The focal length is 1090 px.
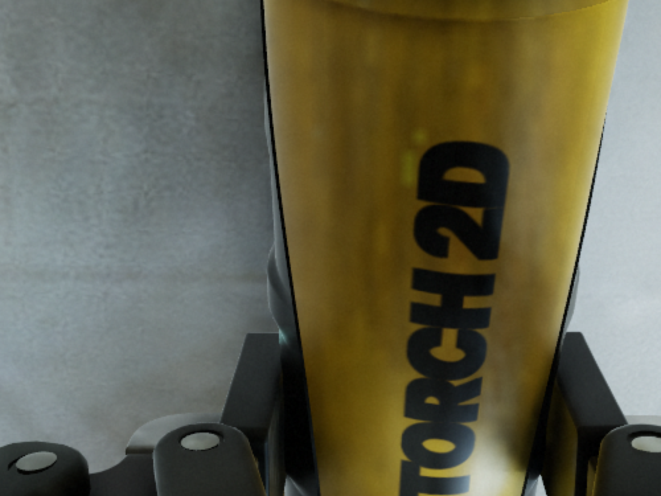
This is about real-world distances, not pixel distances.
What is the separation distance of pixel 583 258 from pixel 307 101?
0.09 metres

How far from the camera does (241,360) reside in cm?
16.4

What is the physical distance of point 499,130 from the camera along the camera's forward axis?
0.12 meters

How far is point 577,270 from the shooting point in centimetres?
14.8

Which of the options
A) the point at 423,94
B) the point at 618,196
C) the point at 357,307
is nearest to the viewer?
the point at 423,94

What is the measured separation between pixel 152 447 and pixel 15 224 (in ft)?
0.18

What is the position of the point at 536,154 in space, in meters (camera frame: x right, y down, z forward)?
(0.023, -0.011, 0.123)

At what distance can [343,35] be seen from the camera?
0.380 feet

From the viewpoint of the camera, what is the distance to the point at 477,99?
0.12 meters

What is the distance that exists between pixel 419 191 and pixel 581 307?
0.306 ft

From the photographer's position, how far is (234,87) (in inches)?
6.61

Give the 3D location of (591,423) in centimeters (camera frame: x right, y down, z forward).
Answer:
(3.4, 2.3, 14.2)

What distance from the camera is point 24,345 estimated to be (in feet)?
0.64

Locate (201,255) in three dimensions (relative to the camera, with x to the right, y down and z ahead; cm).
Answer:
(-2.2, 0.1, 18.8)

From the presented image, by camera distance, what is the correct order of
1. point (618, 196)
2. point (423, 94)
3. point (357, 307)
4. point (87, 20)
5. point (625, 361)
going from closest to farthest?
1. point (423, 94)
2. point (357, 307)
3. point (87, 20)
4. point (618, 196)
5. point (625, 361)

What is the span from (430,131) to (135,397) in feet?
0.35

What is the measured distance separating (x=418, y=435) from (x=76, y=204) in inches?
2.72

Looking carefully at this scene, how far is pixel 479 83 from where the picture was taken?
0.12 meters

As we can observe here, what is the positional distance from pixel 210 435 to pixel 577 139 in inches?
2.25

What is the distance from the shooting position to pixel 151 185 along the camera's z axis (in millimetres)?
177

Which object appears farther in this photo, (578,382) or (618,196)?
(618,196)

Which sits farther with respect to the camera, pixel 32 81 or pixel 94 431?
pixel 94 431
